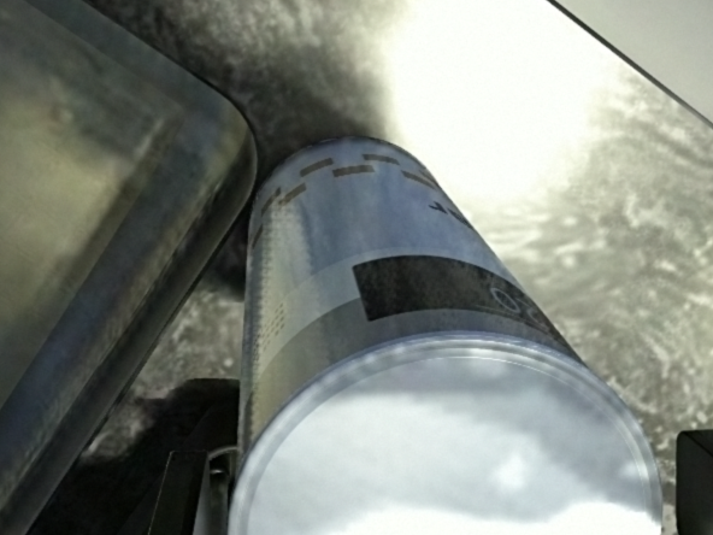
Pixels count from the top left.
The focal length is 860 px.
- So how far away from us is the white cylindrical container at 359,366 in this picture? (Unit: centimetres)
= 13.8
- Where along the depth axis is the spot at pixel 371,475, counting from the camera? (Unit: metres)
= 0.145
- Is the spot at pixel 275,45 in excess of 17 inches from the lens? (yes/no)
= no
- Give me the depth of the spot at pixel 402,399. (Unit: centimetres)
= 14.0
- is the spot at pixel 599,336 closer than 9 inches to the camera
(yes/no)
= no
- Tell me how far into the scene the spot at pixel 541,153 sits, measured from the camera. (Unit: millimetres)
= 316
